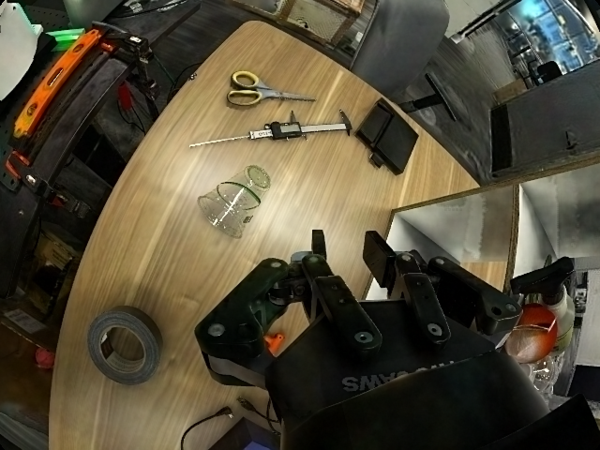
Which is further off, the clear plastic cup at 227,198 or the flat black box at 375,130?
flat black box
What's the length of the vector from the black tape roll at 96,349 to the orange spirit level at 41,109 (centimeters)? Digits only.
35.9
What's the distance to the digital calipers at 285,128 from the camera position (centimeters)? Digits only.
47.8
